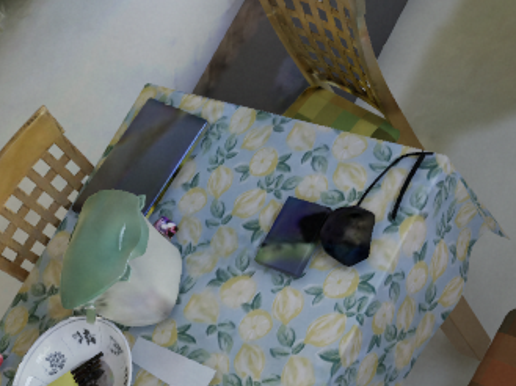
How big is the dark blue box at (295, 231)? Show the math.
Actual size ≈ 16.8 cm
Edge pixels: (276, 270), (311, 202)
Size in the image = √((311 − 276)² + (270 − 202)²) = 76 px
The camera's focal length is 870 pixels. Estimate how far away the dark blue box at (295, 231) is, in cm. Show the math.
Depth = focal length × actual size ÷ size in the image = 870 × 16.8 ÷ 76 = 192.3 cm
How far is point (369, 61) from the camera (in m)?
2.062
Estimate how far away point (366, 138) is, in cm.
191.2
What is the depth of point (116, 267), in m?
1.786
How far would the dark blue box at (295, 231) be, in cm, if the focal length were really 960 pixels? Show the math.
Depth = focal length × actual size ÷ size in the image = 960 × 16.8 ÷ 76 = 212.2 cm
